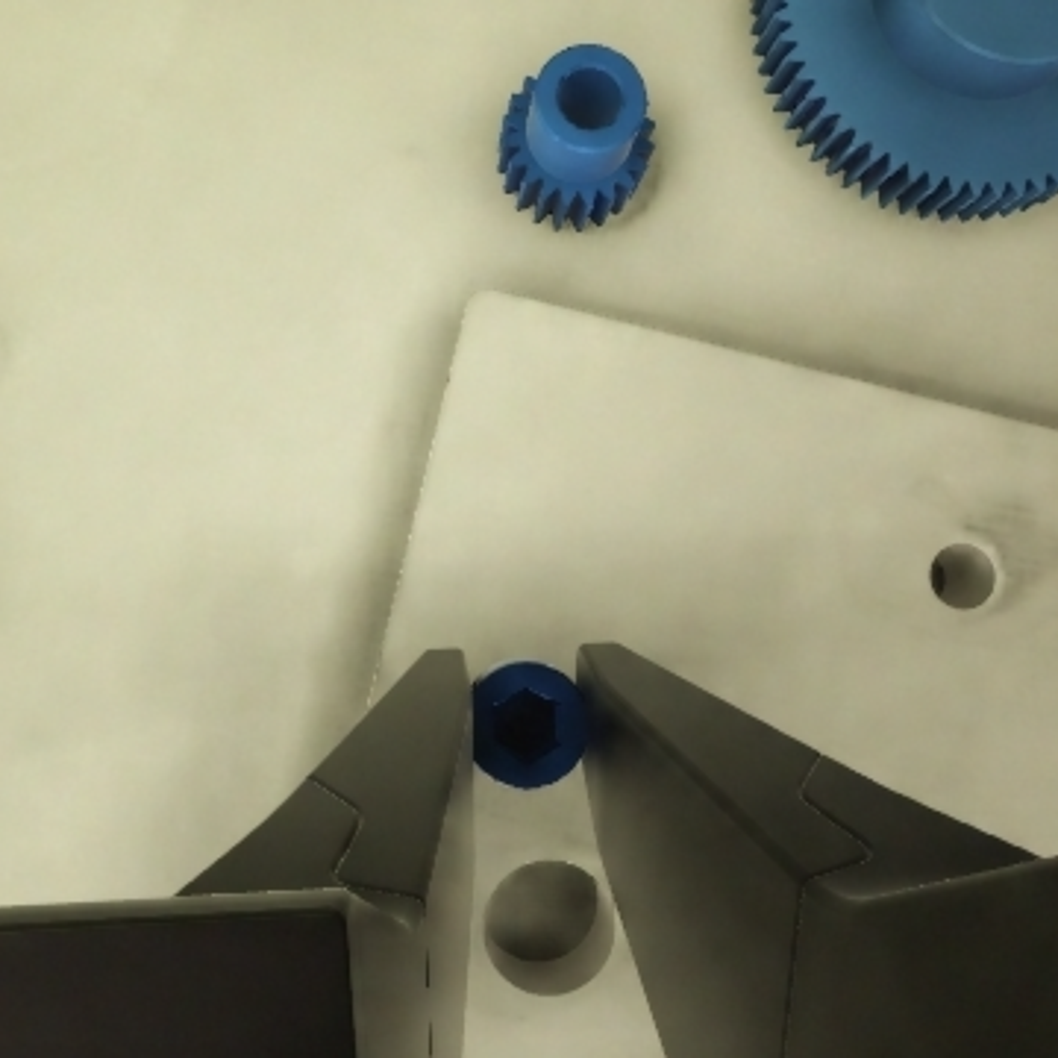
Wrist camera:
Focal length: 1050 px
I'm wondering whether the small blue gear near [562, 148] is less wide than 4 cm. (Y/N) Y
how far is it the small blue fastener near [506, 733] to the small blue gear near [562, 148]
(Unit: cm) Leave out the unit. 7.9
